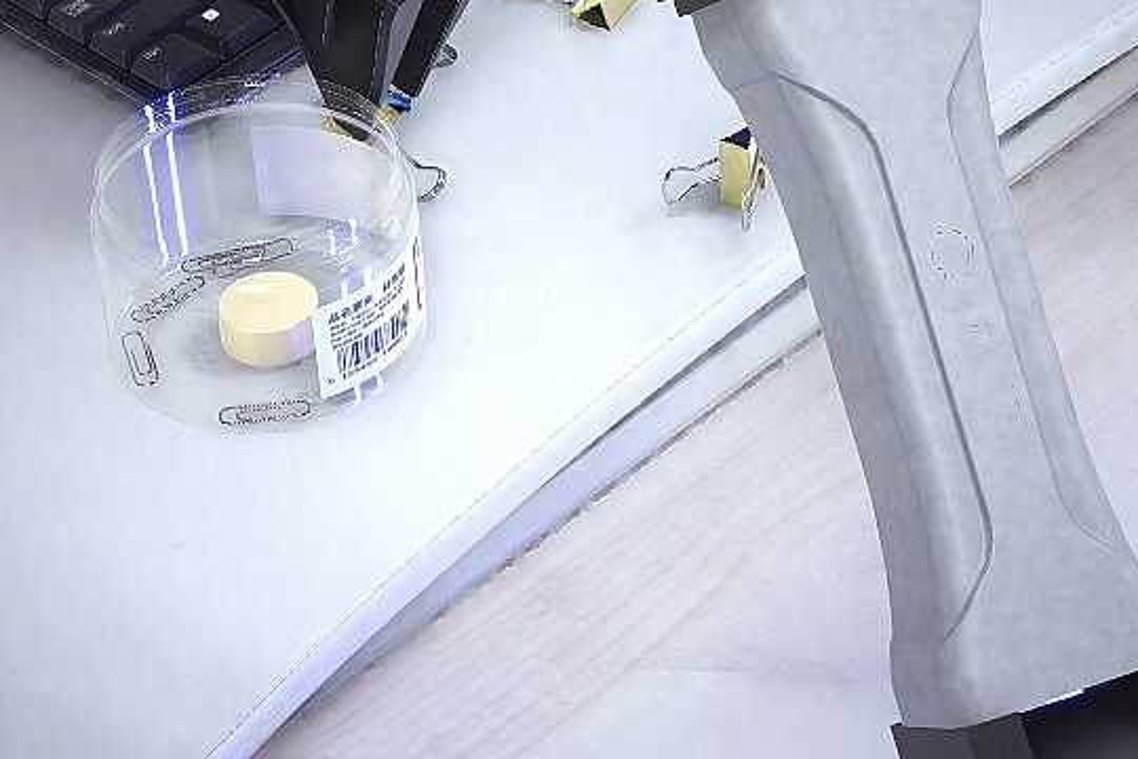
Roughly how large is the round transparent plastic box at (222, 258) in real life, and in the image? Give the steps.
True size ≈ 10.0 cm
Endpoints: (97, 276), (419, 230)
Size in pixels = sqrt((419 - 97)^2 + (276 - 230)^2) = 325 px
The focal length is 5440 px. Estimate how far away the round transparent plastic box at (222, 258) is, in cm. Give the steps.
Depth = focal length * true size / size in pixels = 5440 * 10.0 / 325 = 167.4 cm
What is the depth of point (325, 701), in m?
1.667
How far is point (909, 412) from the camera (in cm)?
137.4
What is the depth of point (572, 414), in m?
1.679
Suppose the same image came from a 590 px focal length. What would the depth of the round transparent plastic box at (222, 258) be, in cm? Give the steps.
Depth = focal length * true size / size in pixels = 590 * 10.0 / 325 = 18.2 cm
